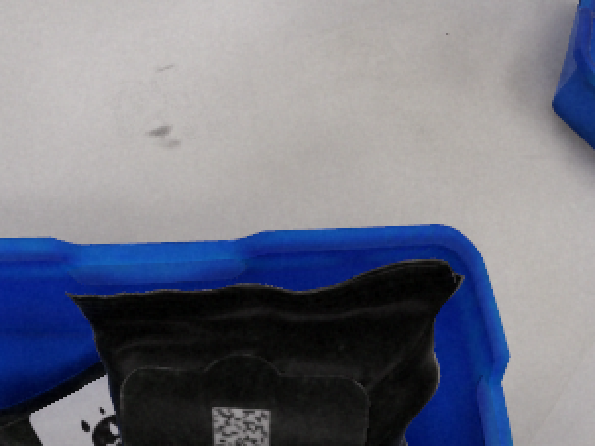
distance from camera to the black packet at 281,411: 9.4cm
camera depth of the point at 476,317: 22.9cm
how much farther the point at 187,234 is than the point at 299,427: 18.6cm
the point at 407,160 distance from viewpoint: 34.9cm
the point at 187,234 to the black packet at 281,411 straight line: 19.8cm
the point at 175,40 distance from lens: 33.0cm
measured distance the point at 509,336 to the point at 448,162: 13.9cm
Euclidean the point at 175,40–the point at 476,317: 27.4cm
